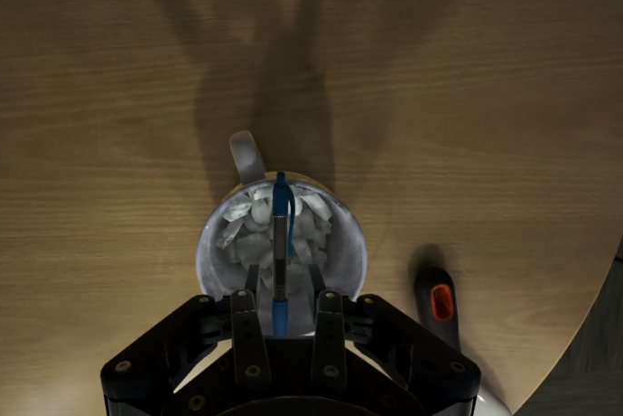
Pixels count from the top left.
Input: Looking at the image, is the surface at (x=10, y=397) situated on the gripper's left or right?
[1] right [2] left
Output: [2]
Input: How much left-right adjustment before the fingers are lined up with the surface at (x=408, y=303)?
[1] right: 0.134 metres [2] left: 0.134 metres
Output: [1]
Input: tool tip to the surface at (x=507, y=9), in tool frame
[1] left: 0.194 metres, down: 0.201 metres and forward: 0.096 metres [2] right: 0.194 metres, down: 0.201 metres and forward: 0.096 metres [3] right: 0.194 metres, up: 0.201 metres and forward: 0.096 metres [4] left: 0.194 metres, up: 0.201 metres and forward: 0.096 metres
Output: [3]
Input: Q: Based on the wrist camera image, which vertical direction must the end effector shift to point directly at the surface at (x=408, y=303)?
[1] up [2] down
Output: [2]
Input: I want to point straight at the surface at (x=10, y=397). In my camera view, up or down?
[1] down [2] up
Output: [1]
